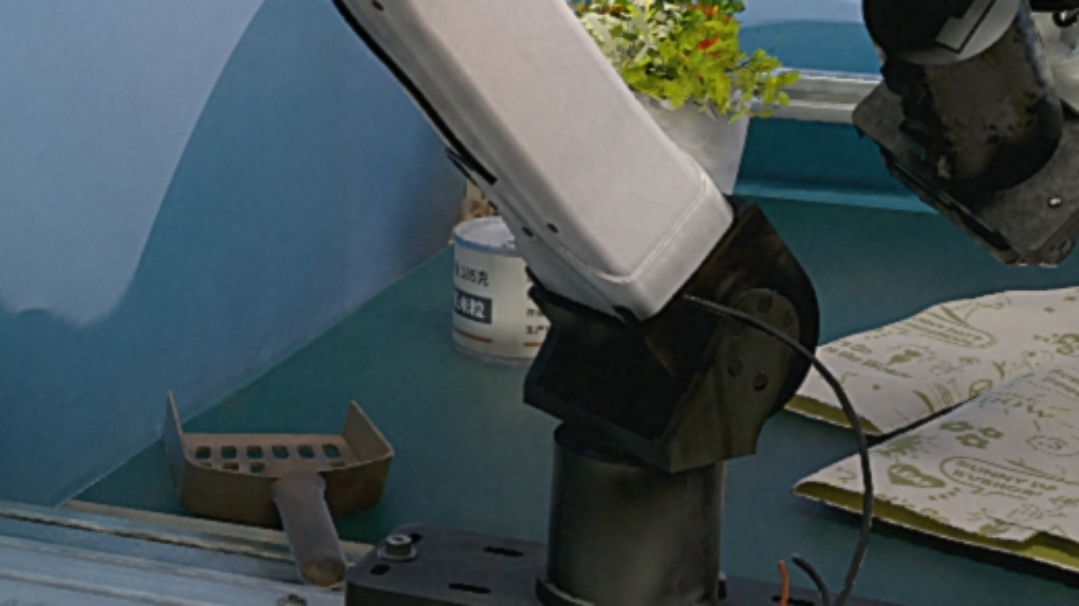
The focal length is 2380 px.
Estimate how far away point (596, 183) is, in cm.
79.2
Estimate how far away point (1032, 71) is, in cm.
90.1
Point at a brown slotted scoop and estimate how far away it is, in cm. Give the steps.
Location: (200, 482)
Edges: (174, 485), (381, 497)
Span in the image = √((381 - 174)² + (497 - 485)²) = 207 px
Actual span ≈ 8.7 cm
Distance = focal length · actual span / span in the image = 2380 · 8.7 / 207 = 100.0 cm
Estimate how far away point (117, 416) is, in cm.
118.5
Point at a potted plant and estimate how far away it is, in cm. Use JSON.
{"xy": [669, 40], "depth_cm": 132.7}
